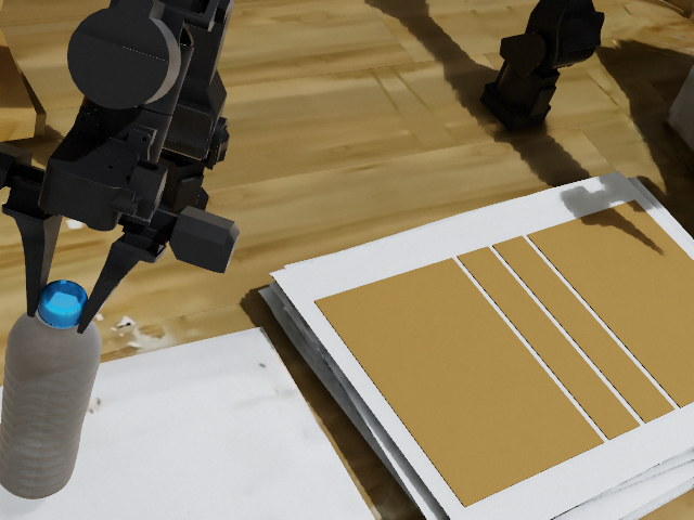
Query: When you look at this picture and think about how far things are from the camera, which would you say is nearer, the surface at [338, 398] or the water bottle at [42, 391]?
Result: water bottle at [42, 391]
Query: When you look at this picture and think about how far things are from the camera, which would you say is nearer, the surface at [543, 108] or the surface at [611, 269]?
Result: surface at [611, 269]
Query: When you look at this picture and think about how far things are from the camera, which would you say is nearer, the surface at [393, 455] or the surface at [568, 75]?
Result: surface at [393, 455]
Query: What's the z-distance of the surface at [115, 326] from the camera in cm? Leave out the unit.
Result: 113.9
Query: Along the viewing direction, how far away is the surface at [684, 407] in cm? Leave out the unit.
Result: 119.3
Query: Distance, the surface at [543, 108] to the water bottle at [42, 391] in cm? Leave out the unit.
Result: 85.2
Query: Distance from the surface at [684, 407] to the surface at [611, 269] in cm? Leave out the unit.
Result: 17.9
